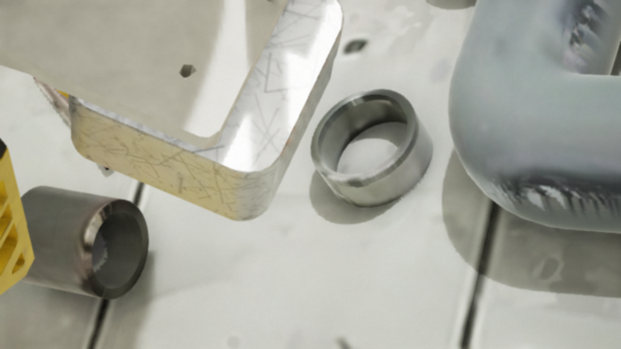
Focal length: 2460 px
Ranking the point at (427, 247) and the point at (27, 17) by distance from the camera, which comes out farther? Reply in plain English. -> Of the point at (427, 247) and the point at (27, 17), the one farther from the camera is the point at (427, 247).
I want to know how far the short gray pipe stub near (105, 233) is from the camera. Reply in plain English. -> The image puts the short gray pipe stub near (105, 233) at a depth of 60.8 centimeters.
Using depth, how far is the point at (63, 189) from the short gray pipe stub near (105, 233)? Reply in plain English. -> A string stretched from the point at (63, 189) to the short gray pipe stub near (105, 233) would measure 1.5 centimeters.
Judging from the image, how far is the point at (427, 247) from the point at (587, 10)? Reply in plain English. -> In the real scene, the point at (427, 247) and the point at (587, 10) are separated by 6.6 centimeters, point to point.
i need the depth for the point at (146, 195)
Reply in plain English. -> In camera coordinates, the point at (146, 195) has a depth of 61.8 centimeters.
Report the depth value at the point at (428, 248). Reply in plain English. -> The distance between the lens and the point at (428, 248) is 57.0 centimeters.
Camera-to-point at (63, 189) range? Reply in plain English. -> The point at (63, 189) sits 60.3 centimeters from the camera.
